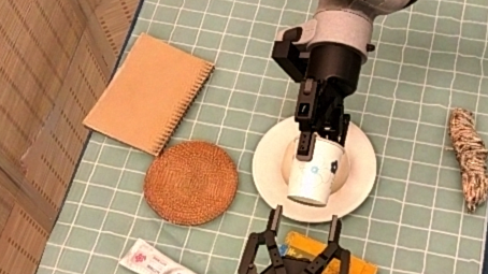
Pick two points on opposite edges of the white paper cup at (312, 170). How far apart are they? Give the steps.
Actual size: about 6.2 cm
Edge pixels: (291, 164), (335, 178)
Size in the image = sqrt((335 - 291)^2 + (178 - 164)^2) = 46 px
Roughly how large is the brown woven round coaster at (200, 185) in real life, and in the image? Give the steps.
Actual size: about 15.7 cm
Edge pixels: (159, 215), (224, 150)
Size in the image = sqrt((224 - 159)^2 + (215 - 150)^2) = 92 px
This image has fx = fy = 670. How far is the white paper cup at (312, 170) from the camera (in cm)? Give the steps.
Distance from the camera = focal length * actual size / size in the image = 670 * 6.2 / 46 = 90.3 cm
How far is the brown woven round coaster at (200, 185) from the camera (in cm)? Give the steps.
Distance from the camera = focal length * actual size / size in the image = 670 * 15.7 / 92 = 114.3 cm
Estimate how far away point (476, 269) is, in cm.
104.3
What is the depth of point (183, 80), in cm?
119.2
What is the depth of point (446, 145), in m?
1.132
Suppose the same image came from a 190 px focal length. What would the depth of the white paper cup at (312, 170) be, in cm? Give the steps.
Distance from the camera = focal length * actual size / size in the image = 190 * 6.2 / 46 = 25.6 cm
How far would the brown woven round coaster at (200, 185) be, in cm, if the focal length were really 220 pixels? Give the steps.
Distance from the camera = focal length * actual size / size in the image = 220 * 15.7 / 92 = 37.5 cm
